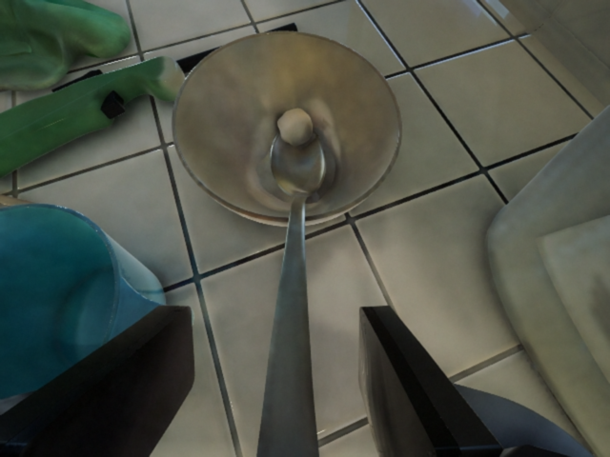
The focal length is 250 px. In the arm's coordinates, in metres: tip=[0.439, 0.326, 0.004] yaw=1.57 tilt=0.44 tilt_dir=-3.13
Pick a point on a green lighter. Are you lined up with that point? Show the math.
Green lighter: at (65, 109)
Spot straight below the gripper: (280, 335)
Error right in the picture: about -0.171 m
Error up in the picture: about 0.151 m
Picture right, in the arm's axes = (cos(yaw), sin(yaw)) = (cos(1.57), sin(1.57)) = (0.001, 1.000)
Picture up, in the arm's axes = (-sin(yaw), cos(yaw)) = (-1.000, 0.001)
Move = error right * picture right + error up * picture up = -0.171 * (0.001, 1.000) + 0.151 * (-1.000, 0.001) = (-0.151, -0.171) m
Goal = tip + move = (0.439, 0.326) + (-0.151, -0.171) = (0.288, 0.155) m
Length of the move = sqrt((-0.151)^2 + (-0.171)^2) = 0.228 m
Lined up (within 0.02 m)? 0.228 >= 0.02, so no
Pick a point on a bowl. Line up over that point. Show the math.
Bowl: at (289, 92)
Spot straight below the gripper: (280, 335)
Error right in the picture: about -0.004 m
Error up in the picture: about 0.158 m
Picture right, in the arm's axes = (cos(yaw), sin(yaw)) = (cos(1.57), sin(1.57)) = (0.001, 1.000)
Picture up, in the arm's axes = (-sin(yaw), cos(yaw)) = (-1.000, 0.001)
Move = error right * picture right + error up * picture up = -0.004 * (0.001, 1.000) + 0.158 * (-1.000, 0.001) = (-0.158, -0.004) m
Goal = tip + move = (0.439, 0.326) + (-0.158, -0.004) = (0.281, 0.322) m
Length of the move = sqrt((-0.158)^2 + (-0.004)^2) = 0.158 m
Lined up before the move (within 0.02 m)? 0.158 >= 0.02, so no
